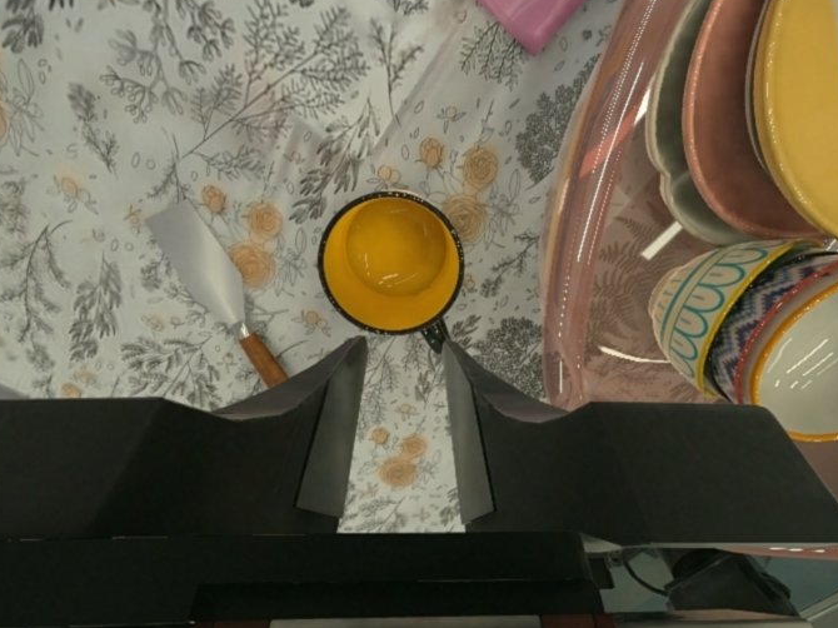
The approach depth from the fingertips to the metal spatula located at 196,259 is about 5.1 inches.
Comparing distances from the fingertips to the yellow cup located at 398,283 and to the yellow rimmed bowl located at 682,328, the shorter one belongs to the yellow cup.
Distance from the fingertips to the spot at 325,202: 6.9 inches.
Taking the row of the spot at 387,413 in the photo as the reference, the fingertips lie above it.
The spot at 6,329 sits 11.9 inches from the camera.
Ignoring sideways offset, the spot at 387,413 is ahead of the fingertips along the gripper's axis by 2.1 inches.
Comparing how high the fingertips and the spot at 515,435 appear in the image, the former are higher.
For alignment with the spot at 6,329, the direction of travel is left.
